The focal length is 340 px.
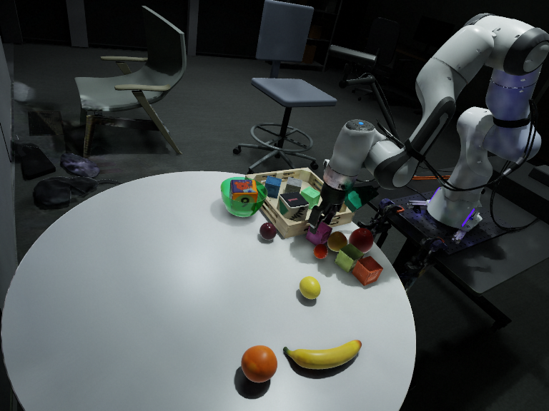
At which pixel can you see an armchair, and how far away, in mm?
(142, 94), 2443 mm

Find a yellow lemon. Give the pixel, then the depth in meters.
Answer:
(308, 285), 0.868 meters

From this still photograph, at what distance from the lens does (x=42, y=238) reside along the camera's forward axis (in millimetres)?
885

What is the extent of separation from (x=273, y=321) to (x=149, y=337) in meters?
0.28

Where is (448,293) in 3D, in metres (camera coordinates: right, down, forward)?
(1.069, 0.542, 2.112)

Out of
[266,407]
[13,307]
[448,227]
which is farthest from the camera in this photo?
[448,227]

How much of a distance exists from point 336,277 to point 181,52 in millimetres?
2132

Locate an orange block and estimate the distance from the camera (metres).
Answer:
[362,269], 0.972 metres

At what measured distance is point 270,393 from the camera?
0.68m

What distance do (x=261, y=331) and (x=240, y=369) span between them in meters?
0.10

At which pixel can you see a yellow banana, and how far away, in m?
(342, 350), 0.744 m

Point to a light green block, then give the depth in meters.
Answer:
(347,252), 0.998 meters

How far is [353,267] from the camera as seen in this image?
1.02 metres

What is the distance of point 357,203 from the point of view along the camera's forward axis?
913 millimetres

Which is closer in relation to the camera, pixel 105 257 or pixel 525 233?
pixel 105 257

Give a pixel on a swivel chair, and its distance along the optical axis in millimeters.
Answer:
(272, 36), 2526 millimeters

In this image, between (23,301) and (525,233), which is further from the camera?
(525,233)

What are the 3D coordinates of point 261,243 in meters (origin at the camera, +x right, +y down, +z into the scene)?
(-0.038, 0.115, 1.036)

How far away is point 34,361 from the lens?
0.64 meters

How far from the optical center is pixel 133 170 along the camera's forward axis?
2.55 metres

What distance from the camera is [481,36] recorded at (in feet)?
2.56

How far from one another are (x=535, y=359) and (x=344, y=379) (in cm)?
170.6

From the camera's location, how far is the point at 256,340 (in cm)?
76.9
